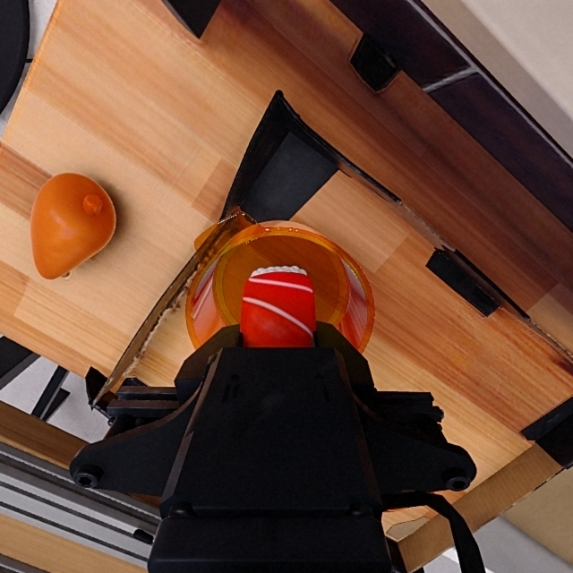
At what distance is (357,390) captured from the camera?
3.74 inches

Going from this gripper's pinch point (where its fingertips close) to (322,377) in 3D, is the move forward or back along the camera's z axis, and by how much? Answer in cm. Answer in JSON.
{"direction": "back", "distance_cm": 8.2}

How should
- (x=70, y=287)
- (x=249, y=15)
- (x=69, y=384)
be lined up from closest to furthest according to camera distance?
(x=249, y=15), (x=70, y=287), (x=69, y=384)

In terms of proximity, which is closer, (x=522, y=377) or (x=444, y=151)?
(x=444, y=151)

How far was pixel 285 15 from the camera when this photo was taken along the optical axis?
148 millimetres

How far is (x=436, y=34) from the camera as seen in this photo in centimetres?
11.3

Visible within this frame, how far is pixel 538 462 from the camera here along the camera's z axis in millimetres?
227

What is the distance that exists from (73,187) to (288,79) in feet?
0.35

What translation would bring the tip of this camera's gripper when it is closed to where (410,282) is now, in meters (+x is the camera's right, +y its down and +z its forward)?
(0.073, -0.025, 0.046)

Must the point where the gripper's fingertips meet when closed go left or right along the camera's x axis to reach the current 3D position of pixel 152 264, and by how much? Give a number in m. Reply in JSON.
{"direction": "left", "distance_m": 0.071}

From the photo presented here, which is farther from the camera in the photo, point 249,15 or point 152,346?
point 152,346

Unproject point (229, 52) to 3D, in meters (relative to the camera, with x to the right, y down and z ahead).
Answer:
(-0.025, -0.105, 0.153)

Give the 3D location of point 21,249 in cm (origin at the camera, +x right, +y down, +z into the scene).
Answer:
(-14.5, -2.0, 18.7)

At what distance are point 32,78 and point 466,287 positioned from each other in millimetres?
241

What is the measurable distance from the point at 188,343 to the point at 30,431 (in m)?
0.17

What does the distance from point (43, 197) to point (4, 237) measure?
62mm

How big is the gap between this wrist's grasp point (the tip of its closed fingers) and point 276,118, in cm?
9.5

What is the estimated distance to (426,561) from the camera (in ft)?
0.81

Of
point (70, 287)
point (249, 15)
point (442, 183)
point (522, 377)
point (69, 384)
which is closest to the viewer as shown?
point (249, 15)

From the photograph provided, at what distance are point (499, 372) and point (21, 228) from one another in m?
0.29

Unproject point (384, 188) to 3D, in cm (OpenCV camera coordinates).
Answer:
(4.3, -4.3, 15.2)

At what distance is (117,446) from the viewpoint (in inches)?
3.19

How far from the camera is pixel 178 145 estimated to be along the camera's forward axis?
167 mm

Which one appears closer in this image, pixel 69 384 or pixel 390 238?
pixel 390 238

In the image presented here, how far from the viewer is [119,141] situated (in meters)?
0.17

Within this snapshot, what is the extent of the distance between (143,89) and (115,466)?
6.16 inches

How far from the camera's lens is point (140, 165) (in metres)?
0.17
